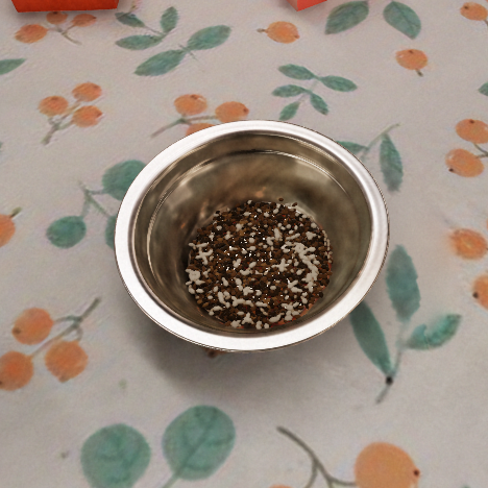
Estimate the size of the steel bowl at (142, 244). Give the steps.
Real span ≈ 13.4 cm
Edges: (113, 236), (389, 236)
Span in the image = 389 - 113 = 276 px
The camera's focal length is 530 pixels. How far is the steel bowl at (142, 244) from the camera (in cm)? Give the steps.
Distance from the camera = focal length * real span / span in the image = 530 * 13.4 / 276 = 25.7 cm
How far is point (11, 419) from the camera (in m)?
0.257
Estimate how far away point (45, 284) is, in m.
0.294
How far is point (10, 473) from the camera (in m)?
0.245
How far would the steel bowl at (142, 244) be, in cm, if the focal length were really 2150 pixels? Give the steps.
Distance from the camera = focal length * real span / span in the image = 2150 * 13.4 / 276 = 104.4 cm
